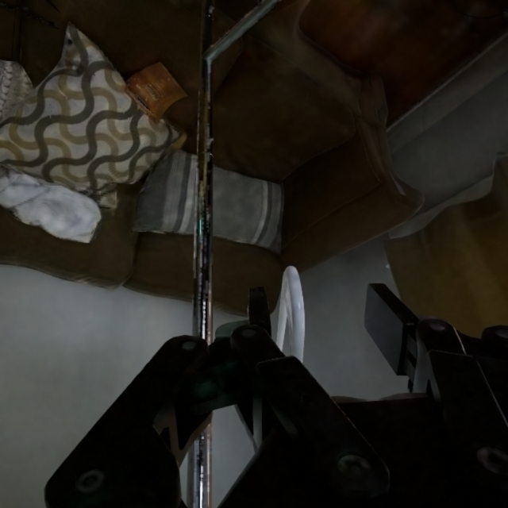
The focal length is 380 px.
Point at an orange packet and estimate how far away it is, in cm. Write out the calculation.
Location: (150, 78)
Opposite edges: (140, 70), (169, 105)
Size in pixels = sqrt((169 - 140)^2 + (105 - 70)^2) = 45 px
Physical size ≈ 12.9 cm
Depth = focal length * physical size / size in pixels = 380 * 12.9 / 45 = 108.9 cm
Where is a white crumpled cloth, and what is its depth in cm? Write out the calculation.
Location: (79, 213)
Opposite edges: (39, 227), (55, 185)
Size in pixels = sqrt((55 - 39)^2 + (227 - 185)^2) = 45 px
Physical size ≈ 14.7 cm
Depth = focal length * physical size / size in pixels = 380 * 14.7 / 45 = 124.1 cm
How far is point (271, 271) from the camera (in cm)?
171.5
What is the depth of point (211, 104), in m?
0.627
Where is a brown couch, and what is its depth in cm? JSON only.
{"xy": [281, 113], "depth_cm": 130.7}
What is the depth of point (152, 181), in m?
1.380
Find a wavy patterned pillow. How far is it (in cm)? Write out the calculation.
Location: (88, 95)
Opposite edges: (34, 177), (123, 80)
Size in pixels = sqrt((123 - 34)^2 + (177 - 80)^2) = 132 px
Physical size ≈ 38.9 cm
Depth = focal length * physical size / size in pixels = 380 * 38.9 / 132 = 112.0 cm
